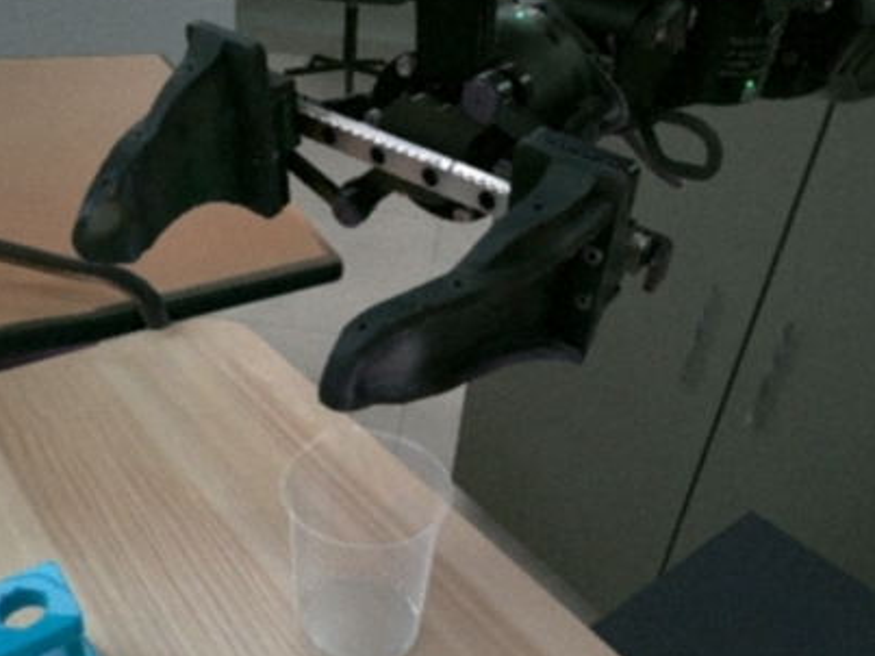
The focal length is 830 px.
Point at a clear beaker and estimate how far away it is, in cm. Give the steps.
Pixel: (350, 554)
Endpoints: (291, 531), (431, 568)
Span in the image = sqrt((431 - 291)^2 + (568 - 531)^2) = 145 px
Real span: about 6.5 cm
Distance from the camera = focal length * real span / span in the image = 830 * 6.5 / 145 = 37.2 cm
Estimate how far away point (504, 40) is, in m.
0.254
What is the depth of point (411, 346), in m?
0.193
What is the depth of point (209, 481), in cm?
49.5
